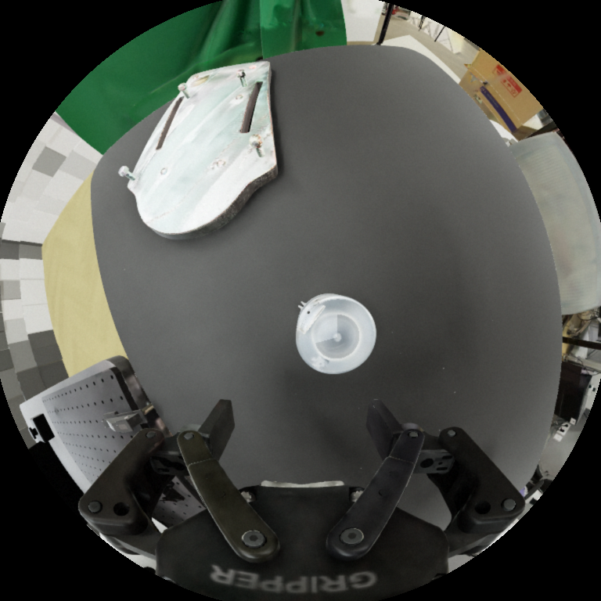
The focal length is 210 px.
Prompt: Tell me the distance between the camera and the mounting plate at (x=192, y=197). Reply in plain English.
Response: About 0.172 m.

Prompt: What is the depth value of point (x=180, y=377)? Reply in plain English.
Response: Estimated at 0.203 m.

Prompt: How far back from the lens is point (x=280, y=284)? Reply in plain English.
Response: That's 0.196 m.

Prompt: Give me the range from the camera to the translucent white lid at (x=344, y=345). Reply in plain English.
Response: The translucent white lid at (x=344, y=345) sits about 0.147 m away.

